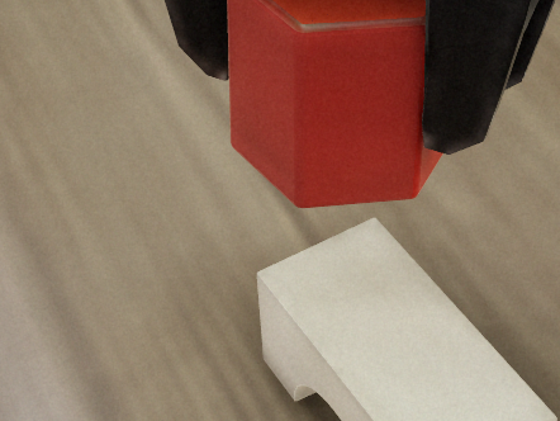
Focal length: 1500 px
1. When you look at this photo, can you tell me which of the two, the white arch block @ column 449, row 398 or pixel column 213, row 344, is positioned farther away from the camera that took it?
I'd go with pixel column 213, row 344.
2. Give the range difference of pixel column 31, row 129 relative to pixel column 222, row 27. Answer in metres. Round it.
0.11 m more distance.
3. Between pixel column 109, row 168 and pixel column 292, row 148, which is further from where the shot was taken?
Pixel column 109, row 168 is the more distant one.
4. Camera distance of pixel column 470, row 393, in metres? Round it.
That's 0.28 m.
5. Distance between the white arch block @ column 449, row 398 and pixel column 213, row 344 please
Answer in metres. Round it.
Around 0.07 m.
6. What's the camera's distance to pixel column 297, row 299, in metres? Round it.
0.29 m or so.
